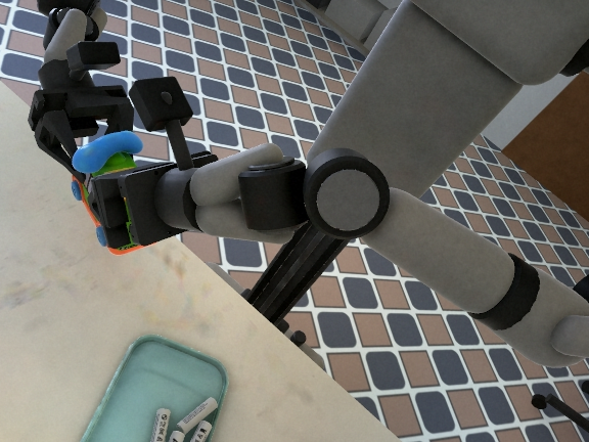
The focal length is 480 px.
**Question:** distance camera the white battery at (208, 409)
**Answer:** Roughly 53.8 centimeters.

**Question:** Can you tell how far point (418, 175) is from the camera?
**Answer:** Roughly 62.5 centimeters.

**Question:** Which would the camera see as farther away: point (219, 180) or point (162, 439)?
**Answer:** Point (162, 439).

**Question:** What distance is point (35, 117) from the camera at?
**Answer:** Roughly 55.7 centimeters.

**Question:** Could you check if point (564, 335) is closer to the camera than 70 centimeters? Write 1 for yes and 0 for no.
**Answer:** 1

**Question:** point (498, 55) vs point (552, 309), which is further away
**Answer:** Point (498, 55).

